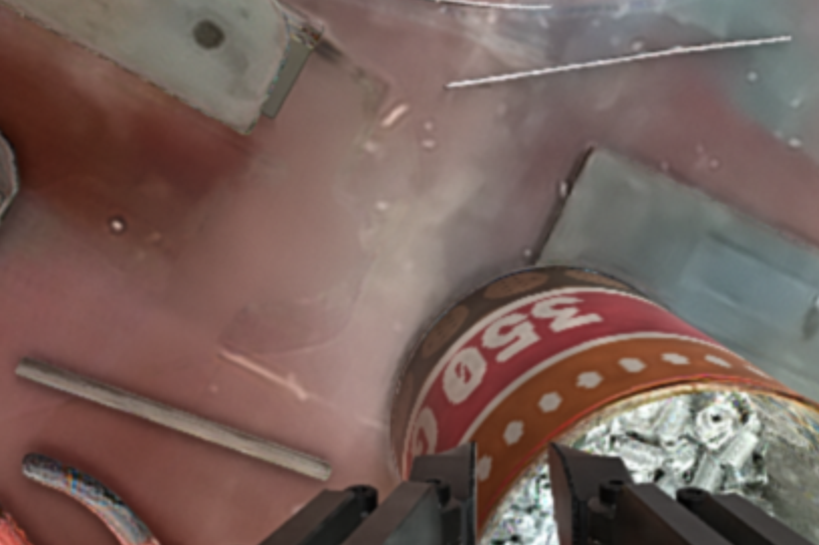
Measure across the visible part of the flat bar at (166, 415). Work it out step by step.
Actual size ~ 13.9 cm
Opposite edges: (18, 364), (329, 471)
Apparent size = sqrt((329 - 18)**2 + (471 - 364)**2) = 329 px
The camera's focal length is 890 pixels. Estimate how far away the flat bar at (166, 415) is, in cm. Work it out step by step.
Depth = focal length * actual size / apparent size = 890 * 13.9 / 329 = 37.6 cm
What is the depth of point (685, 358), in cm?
27.5
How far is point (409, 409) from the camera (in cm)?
36.7
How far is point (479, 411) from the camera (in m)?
0.297
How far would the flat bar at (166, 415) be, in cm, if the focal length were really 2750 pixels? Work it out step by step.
Depth = focal length * actual size / apparent size = 2750 * 13.9 / 329 = 116.2 cm
